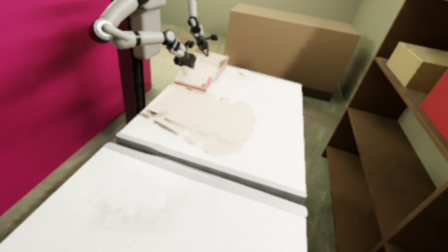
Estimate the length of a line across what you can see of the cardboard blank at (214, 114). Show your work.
Real size ≈ 43.7 cm
Endpoints: (164, 97), (252, 127)
Size in pixels = √((252 − 164)² + (127 − 97)²) = 93 px
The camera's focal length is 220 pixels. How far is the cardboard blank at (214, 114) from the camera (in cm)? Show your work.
Depth = focal length × real size / size in pixels = 220 × 43.7 / 93 = 103.4 cm
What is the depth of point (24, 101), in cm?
127.6
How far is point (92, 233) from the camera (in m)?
0.547
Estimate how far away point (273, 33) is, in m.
2.688
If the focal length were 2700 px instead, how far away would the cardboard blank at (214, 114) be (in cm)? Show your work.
Depth = focal length × real size / size in pixels = 2700 × 43.7 / 93 = 1268.7 cm
